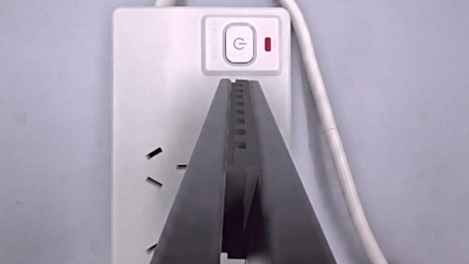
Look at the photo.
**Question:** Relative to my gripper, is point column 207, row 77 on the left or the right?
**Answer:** Left

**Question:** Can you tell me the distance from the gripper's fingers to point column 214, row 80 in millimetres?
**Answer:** ~37mm

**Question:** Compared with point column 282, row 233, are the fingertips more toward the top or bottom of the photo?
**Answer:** Top

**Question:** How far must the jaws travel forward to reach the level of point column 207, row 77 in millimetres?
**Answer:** ~36mm

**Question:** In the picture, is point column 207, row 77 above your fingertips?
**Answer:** Yes

